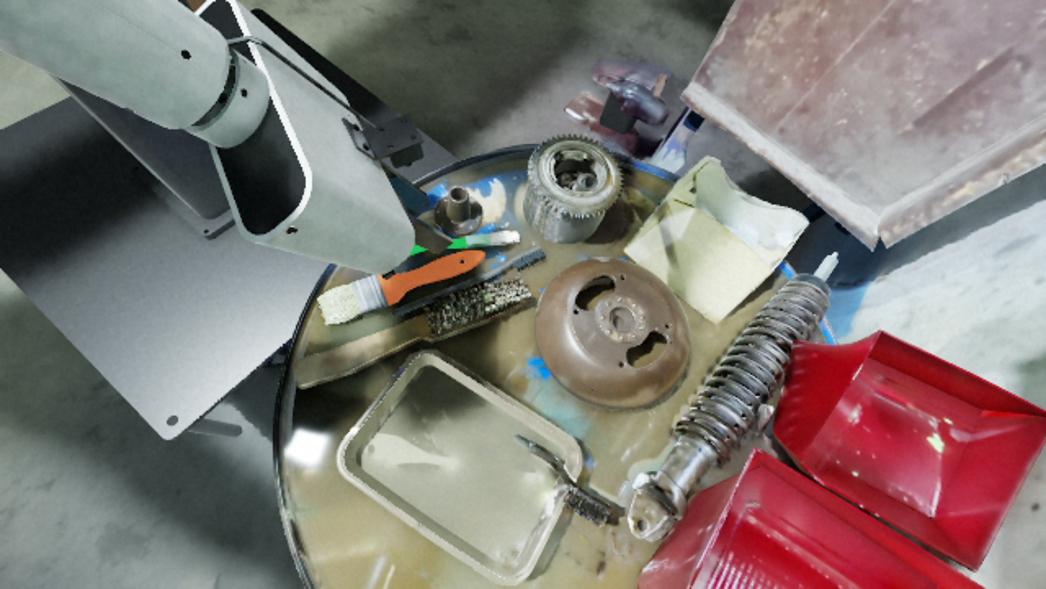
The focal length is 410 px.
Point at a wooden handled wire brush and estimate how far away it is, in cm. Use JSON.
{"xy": [478, 300], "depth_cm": 38.8}
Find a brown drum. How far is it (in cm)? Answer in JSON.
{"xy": [569, 336], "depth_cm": 38.3}
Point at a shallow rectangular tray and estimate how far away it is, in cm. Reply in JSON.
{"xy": [482, 480], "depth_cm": 34.6}
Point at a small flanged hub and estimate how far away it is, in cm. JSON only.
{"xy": [456, 218], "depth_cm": 44.8}
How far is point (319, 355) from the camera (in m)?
0.37
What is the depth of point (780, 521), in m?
0.35
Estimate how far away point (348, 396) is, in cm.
37.1
